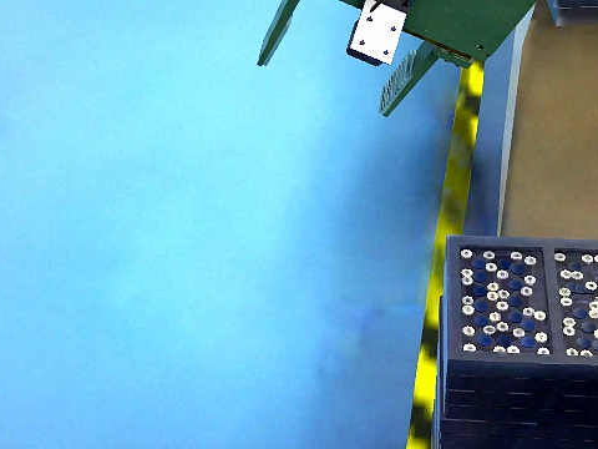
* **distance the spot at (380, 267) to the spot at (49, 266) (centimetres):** 59
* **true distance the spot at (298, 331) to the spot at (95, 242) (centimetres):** 43
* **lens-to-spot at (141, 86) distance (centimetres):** 249
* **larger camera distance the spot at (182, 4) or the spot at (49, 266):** spot at (182, 4)
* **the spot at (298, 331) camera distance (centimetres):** 196
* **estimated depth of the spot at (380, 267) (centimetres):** 207
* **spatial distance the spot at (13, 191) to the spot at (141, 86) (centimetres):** 39
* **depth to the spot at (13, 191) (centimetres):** 225
